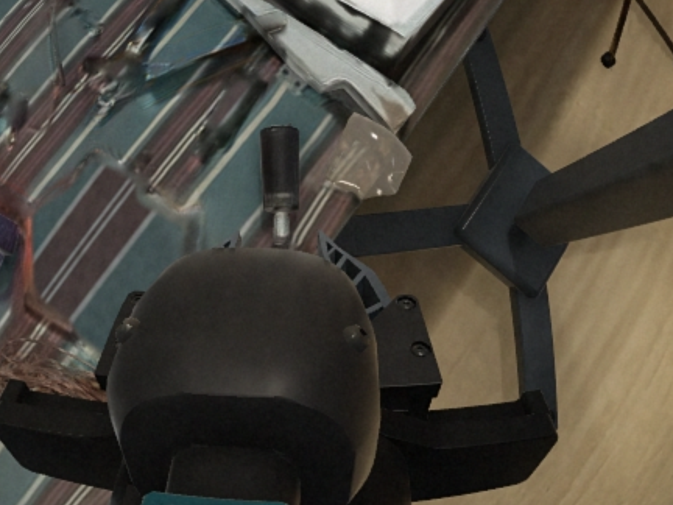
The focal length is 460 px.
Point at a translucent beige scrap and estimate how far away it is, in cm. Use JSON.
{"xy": [354, 167], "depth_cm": 23.4}
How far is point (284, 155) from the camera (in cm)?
23.3
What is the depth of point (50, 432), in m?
0.088
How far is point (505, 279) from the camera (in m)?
0.948
